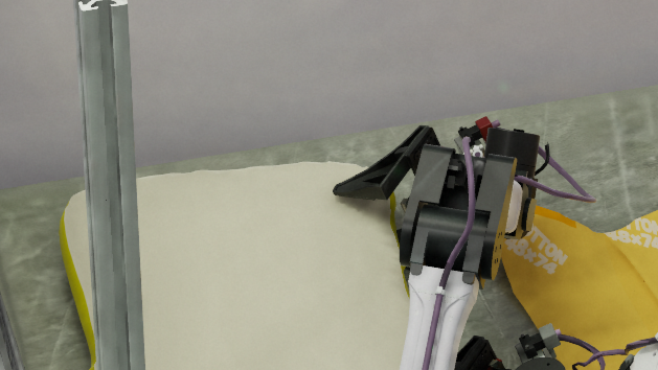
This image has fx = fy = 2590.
[request] How far is pixel [585, 168] from me, looking through this camera?
[reply] 3.05 m
[request] How far is pixel [128, 176] from me, looking through this camera?
[reply] 1.72 m
[request] How far is pixel [446, 244] from me, looking through this camera?
[reply] 2.46 m
